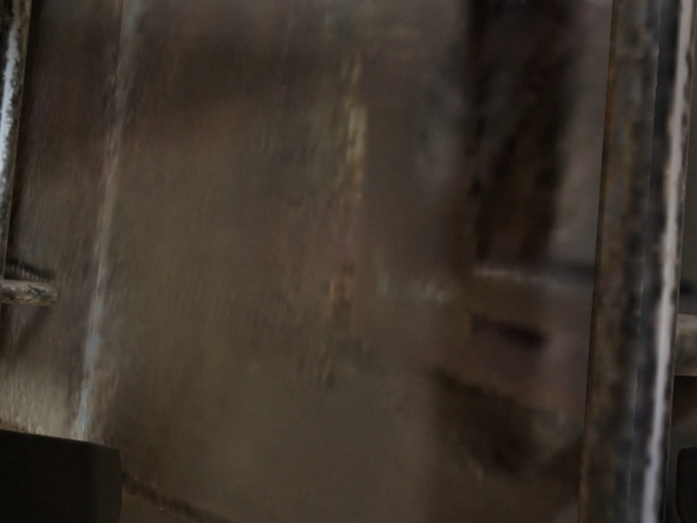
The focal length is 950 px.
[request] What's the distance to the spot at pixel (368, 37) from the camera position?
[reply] 23.3 centimeters
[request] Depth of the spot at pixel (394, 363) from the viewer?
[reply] 21.3 centimeters
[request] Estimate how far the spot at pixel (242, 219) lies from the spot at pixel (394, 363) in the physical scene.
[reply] 7.9 centimeters
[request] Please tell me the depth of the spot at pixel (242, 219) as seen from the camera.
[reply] 27.1 centimeters
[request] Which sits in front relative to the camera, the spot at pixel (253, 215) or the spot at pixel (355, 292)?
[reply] the spot at pixel (355, 292)
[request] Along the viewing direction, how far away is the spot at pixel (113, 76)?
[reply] 35.7 centimeters
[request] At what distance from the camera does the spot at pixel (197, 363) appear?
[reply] 28.4 centimeters
